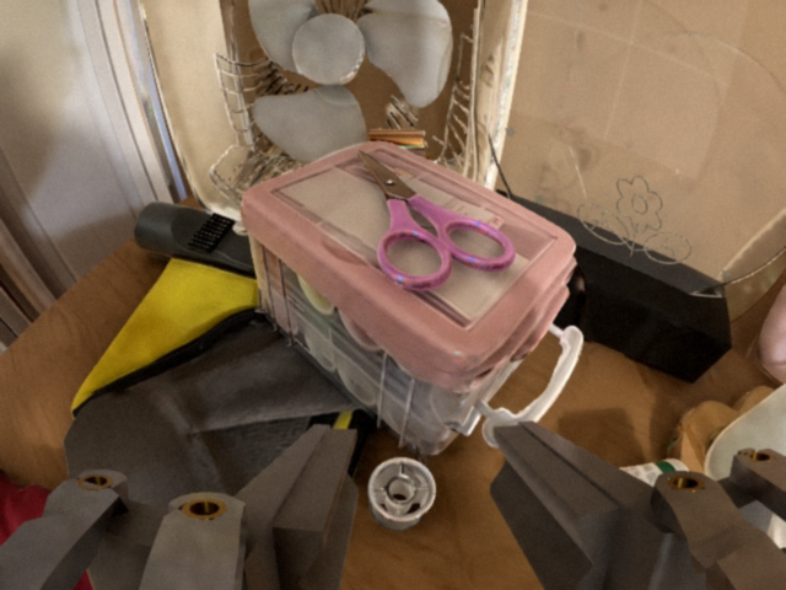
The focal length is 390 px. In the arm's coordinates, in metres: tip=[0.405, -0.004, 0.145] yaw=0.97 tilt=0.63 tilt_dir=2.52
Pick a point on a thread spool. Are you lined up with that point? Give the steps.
Thread spool: pixel (398, 477)
Going straight down, the gripper lands at: (412, 501)
Error right in the image ~ -0.007 m
Error up in the image ~ 0.004 m
Image right, in the arm's axes = (cos(yaw), sin(yaw)) = (cos(0.97), sin(0.97)) = (0.565, 0.825)
Image up, in the arm's axes = (-sin(yaw), cos(yaw)) = (-0.825, 0.565)
Move = error right * image right + error up * image up = -0.007 * (0.565, 0.825) + 0.004 * (-0.825, 0.565) = (-0.007, -0.004) m
New position = tip + move = (0.405, -0.004) + (-0.007, -0.004) = (0.398, -0.008) m
Length of the move = sqrt((-0.007)**2 + (-0.004)**2) = 0.008 m
Lined up (within 0.02 m)? 0.008 < 0.02, so yes
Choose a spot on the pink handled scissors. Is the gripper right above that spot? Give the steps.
Pink handled scissors: pixel (402, 214)
Going straight down, the gripper lands at: (412, 501)
Error right in the image ~ -0.006 m
Error up in the image ~ 0.086 m
Image right, in the arm's axes = (cos(yaw), sin(yaw)) = (cos(0.97), sin(0.97)) = (0.565, 0.825)
Image up, in the arm's axes = (-sin(yaw), cos(yaw)) = (-0.825, 0.565)
Move = error right * image right + error up * image up = -0.006 * (0.565, 0.825) + 0.086 * (-0.825, 0.565) = (-0.074, 0.044) m
New position = tip + move = (0.405, -0.004) + (-0.074, 0.044) = (0.331, 0.040) m
Length of the move = sqrt((-0.074)**2 + 0.044**2) = 0.086 m
Lined up (within 0.02 m)? 0.086 >= 0.02, so no
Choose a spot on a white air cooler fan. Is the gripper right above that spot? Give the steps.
White air cooler fan: pixel (194, 64)
Going straight down, the gripper lands at: (412, 501)
Error right in the image ~ -0.146 m
Error up in the image ~ 0.229 m
Image right, in the arm's axes = (cos(yaw), sin(yaw)) = (cos(0.97), sin(0.97)) = (0.565, 0.825)
Image up, in the arm's axes = (-sin(yaw), cos(yaw)) = (-0.825, 0.565)
Move = error right * image right + error up * image up = -0.146 * (0.565, 0.825) + 0.229 * (-0.825, 0.565) = (-0.271, 0.009) m
New position = tip + move = (0.405, -0.004) + (-0.271, 0.009) = (0.134, 0.005) m
Length of the move = sqrt((-0.271)**2 + 0.009**2) = 0.271 m
Lined up (within 0.02 m)? 0.271 >= 0.02, so no
